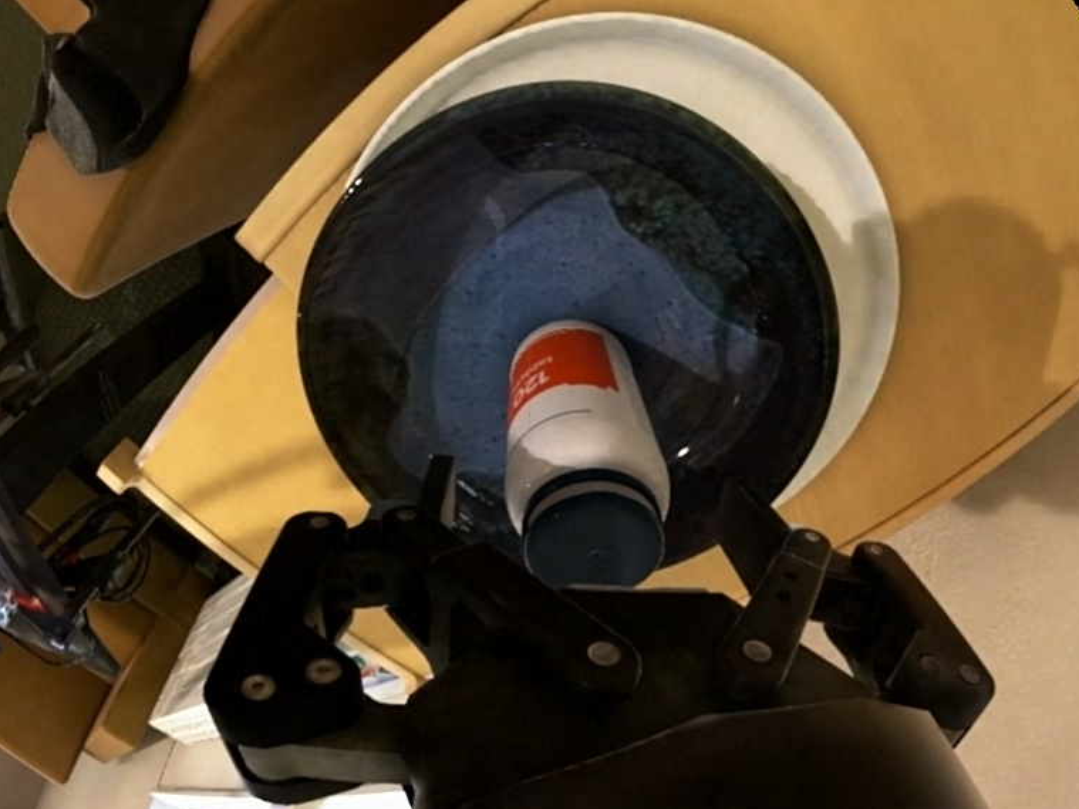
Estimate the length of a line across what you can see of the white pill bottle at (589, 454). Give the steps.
True size ≈ 4.6 cm
Endpoints: (507, 454), (660, 454)
Size in the image = 660 - 507 = 153 px
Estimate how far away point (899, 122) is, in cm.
14.0
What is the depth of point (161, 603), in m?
1.27
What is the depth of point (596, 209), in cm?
17.1
